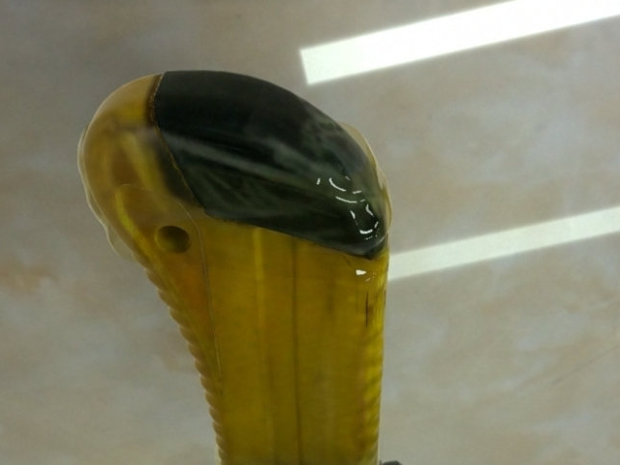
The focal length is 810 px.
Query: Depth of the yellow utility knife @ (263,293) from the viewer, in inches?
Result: Maybe 3.7 inches.
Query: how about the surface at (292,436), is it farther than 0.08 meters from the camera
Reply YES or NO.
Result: YES
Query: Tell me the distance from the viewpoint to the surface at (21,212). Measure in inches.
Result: The depth is 6.8 inches.
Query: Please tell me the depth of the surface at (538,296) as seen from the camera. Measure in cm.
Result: Its depth is about 20.5 centimeters.
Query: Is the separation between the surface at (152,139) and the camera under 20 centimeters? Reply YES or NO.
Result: YES
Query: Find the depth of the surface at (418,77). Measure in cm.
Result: Depth: 16.1 centimeters.
